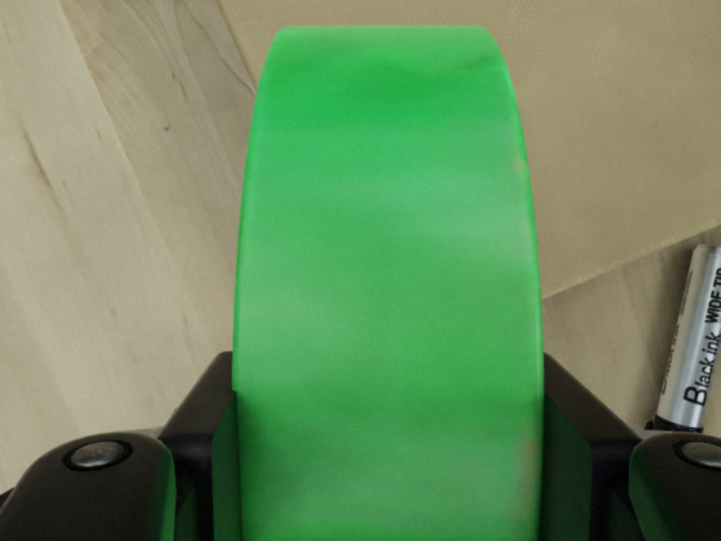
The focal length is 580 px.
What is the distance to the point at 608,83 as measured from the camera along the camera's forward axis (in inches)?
8.01

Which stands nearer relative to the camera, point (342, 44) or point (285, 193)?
point (285, 193)

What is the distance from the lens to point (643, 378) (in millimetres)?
306

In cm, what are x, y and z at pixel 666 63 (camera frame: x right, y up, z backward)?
(10.7, 7.3, -20.3)

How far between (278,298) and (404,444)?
25 mm

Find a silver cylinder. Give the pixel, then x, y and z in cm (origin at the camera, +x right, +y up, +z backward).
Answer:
(682, 379), at (16.0, -5.4, -28.6)

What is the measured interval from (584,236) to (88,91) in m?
0.24

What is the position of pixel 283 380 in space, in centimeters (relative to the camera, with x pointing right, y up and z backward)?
(-1.0, -1.4, -7.4)

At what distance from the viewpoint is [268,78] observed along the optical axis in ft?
0.30

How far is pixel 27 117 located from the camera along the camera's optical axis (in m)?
0.29

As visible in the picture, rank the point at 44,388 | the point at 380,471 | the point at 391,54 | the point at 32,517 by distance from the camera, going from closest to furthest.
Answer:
the point at 32,517
the point at 380,471
the point at 391,54
the point at 44,388

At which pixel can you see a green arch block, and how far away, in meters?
[331, 250], 0.077 meters

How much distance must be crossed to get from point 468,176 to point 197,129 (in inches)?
9.33

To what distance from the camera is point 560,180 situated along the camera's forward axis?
0.21 m

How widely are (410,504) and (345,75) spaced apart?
0.211 feet

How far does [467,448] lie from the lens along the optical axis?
0.07 metres

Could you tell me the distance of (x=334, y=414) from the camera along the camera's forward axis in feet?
0.24

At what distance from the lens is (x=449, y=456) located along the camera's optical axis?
74 mm

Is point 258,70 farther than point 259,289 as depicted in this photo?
Yes
